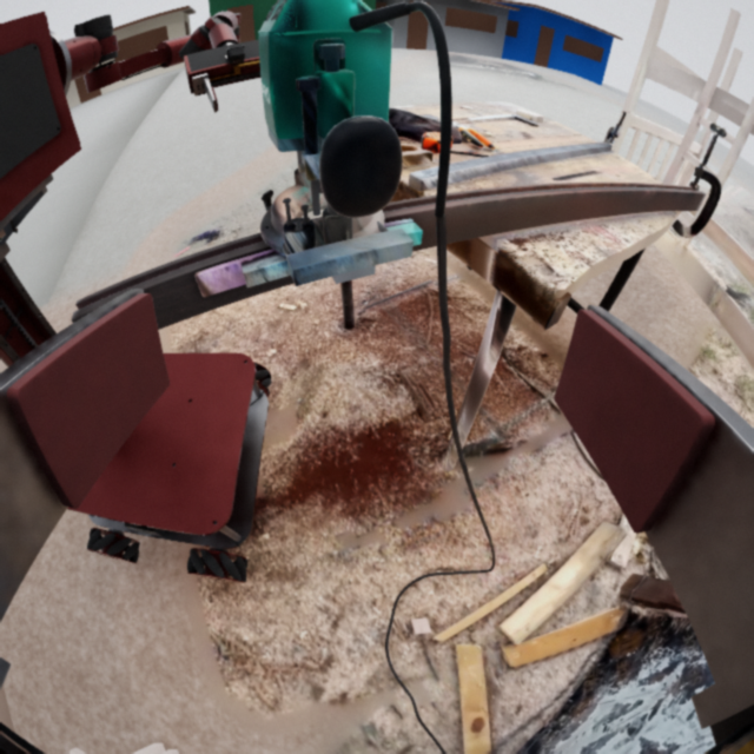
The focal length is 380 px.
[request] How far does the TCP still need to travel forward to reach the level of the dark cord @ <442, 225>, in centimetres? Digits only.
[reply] 27.3
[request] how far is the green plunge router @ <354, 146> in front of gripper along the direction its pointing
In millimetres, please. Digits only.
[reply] 217
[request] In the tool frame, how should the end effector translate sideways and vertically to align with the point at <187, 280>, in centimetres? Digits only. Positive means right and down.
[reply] (-21.5, 6.4)
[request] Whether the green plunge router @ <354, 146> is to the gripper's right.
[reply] no
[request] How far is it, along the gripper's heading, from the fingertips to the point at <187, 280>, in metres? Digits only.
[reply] 0.320
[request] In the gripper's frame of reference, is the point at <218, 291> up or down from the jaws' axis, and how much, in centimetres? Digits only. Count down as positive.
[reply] 8.2
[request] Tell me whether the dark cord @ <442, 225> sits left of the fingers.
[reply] no
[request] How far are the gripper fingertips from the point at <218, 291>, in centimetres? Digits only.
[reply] 38.6
